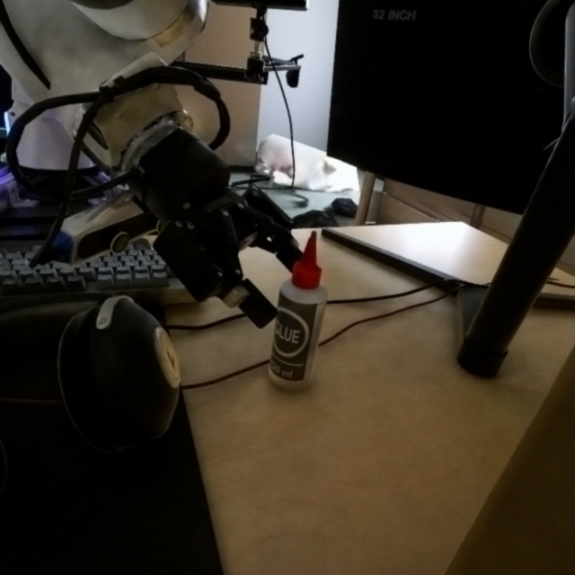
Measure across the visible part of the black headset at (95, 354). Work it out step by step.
Actual size ≈ 7.7 cm
Edge pixels: (61, 390), (142, 308)
Size in the image = √((142 − 61)² + (390 − 308)²) = 115 px
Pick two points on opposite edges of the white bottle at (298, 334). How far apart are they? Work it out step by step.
Actual size ≈ 4.1 cm
Edge pixels: (274, 331), (319, 338)
Size in the image = √((319 − 274)² + (338 − 331)²) = 46 px
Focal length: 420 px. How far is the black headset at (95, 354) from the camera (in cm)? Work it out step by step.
Distance from the camera = focal length × actual size / size in the image = 420 × 7.7 / 115 = 28.1 cm
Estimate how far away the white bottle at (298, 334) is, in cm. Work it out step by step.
Distance from the camera = focal length × actual size / size in the image = 420 × 4.1 / 46 = 37.4 cm
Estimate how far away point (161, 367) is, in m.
0.286
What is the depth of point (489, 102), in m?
0.517
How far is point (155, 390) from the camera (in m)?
0.275
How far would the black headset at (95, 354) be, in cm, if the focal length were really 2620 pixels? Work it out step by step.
Distance from the camera = focal length × actual size / size in the image = 2620 × 7.7 / 115 = 175.4 cm
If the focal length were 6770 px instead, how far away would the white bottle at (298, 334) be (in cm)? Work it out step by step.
Distance from the camera = focal length × actual size / size in the image = 6770 × 4.1 / 46 = 603.4 cm
